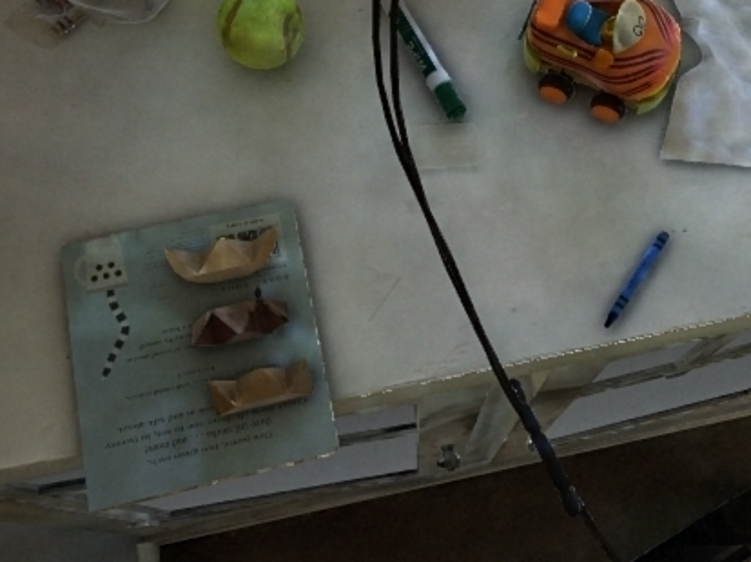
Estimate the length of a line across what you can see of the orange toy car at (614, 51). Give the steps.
True span: about 12.2 cm
Endpoints: (526, 19), (676, 74)
Span in pixels = sqrt((676 - 526)^2 + (74 - 19)^2) = 160 px
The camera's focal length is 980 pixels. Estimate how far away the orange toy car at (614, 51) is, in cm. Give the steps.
Depth = focal length * true span / span in pixels = 980 * 12.2 / 160 = 74.7 cm
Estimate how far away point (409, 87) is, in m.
0.758
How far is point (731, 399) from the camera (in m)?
1.607
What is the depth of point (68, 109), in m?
0.732
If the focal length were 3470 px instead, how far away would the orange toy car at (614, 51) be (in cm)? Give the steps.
Depth = focal length * true span / span in pixels = 3470 * 12.2 / 160 = 264.6 cm
